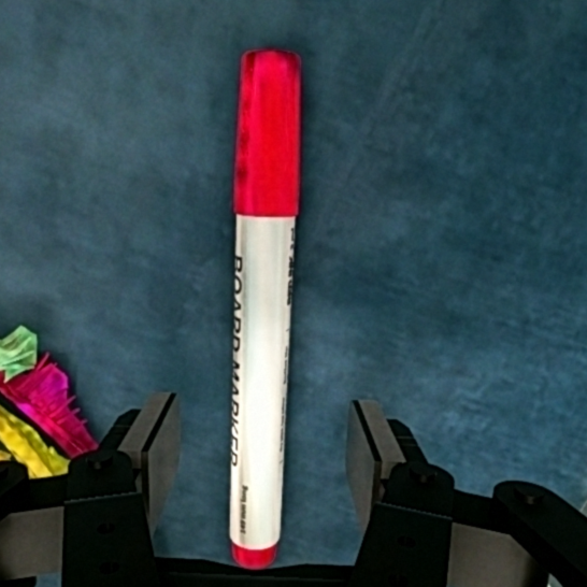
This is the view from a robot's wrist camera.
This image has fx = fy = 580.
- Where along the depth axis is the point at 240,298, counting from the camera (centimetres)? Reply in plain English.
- From where the picture was taken, the point at 240,298 is about 15.6 centimeters away.
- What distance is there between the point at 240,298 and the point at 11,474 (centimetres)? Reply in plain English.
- Measured in 3D, the distance from the point at 240,298 to the point at 11,474 is 7.2 centimeters.
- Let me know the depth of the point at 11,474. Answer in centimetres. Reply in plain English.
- The camera is separated from the point at 11,474 by 10.4 centimeters.
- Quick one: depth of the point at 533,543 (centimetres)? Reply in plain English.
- The point at 533,543 appears at a camera distance of 9.6 centimeters.
